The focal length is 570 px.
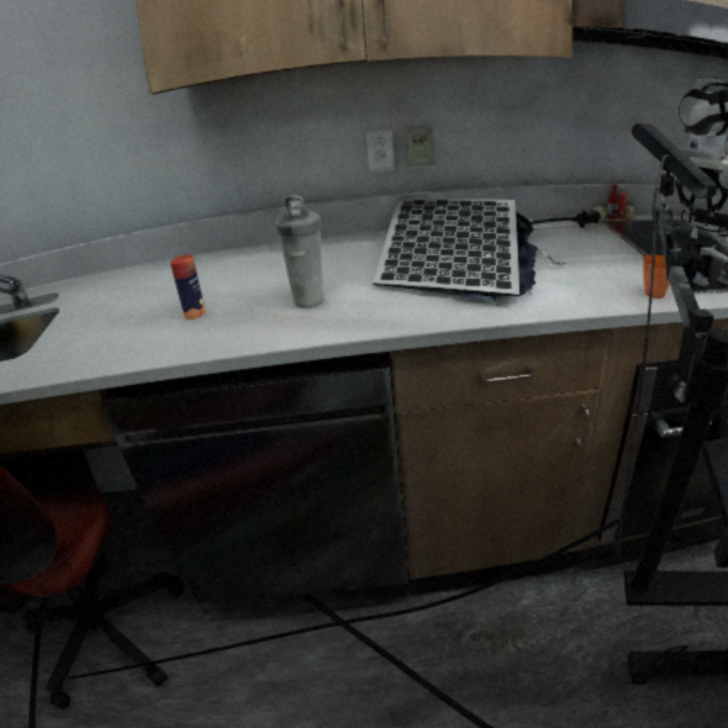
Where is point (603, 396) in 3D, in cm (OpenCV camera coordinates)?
(53.6, 6.8, 120.5)

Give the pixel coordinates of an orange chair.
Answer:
[44, 550]

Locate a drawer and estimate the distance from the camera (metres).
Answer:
(482, 372), 1.138 metres

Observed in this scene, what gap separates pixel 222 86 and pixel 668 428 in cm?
140.2

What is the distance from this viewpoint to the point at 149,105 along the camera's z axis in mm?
1364

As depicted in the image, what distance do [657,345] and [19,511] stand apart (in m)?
1.38

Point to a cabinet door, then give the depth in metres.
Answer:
(463, 486), 1.314 metres

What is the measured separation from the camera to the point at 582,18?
0.96 meters

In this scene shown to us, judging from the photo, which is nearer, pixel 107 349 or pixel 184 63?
pixel 184 63

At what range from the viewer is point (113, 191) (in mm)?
1478

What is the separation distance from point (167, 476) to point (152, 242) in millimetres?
710

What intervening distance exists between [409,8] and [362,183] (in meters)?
0.59

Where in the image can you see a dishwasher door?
(312,477)

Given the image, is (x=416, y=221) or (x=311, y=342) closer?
(x=311, y=342)

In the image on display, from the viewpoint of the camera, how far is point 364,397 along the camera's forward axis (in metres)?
1.13

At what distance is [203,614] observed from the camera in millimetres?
1563

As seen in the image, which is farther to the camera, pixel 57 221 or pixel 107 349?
pixel 57 221

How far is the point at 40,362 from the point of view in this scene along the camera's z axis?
3.791 ft

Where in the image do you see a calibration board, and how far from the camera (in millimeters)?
(444, 258), 1255 millimeters

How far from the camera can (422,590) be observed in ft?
5.18

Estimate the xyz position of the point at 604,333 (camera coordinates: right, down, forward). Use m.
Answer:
(0.496, -0.068, 1.112)

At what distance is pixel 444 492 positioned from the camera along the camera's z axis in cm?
132.0
